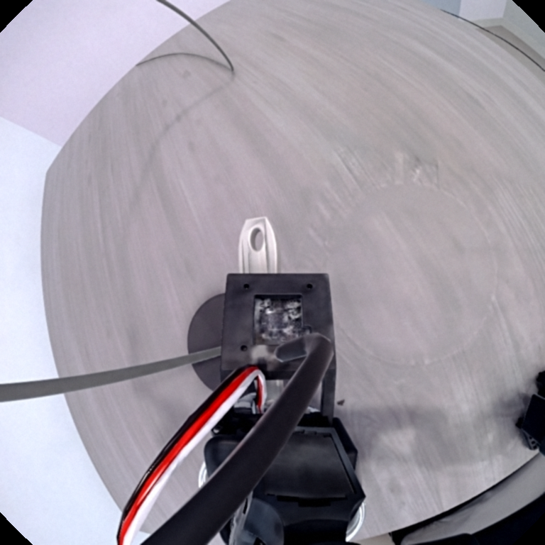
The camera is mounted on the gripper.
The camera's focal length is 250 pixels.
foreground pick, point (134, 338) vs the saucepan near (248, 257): The saucepan near (248, 257)
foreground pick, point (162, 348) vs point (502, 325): Point (502, 325)
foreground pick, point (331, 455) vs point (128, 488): Point (331, 455)
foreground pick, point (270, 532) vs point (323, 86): Point (270, 532)
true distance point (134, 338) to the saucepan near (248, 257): 10.8 in
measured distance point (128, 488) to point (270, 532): 21.3 in
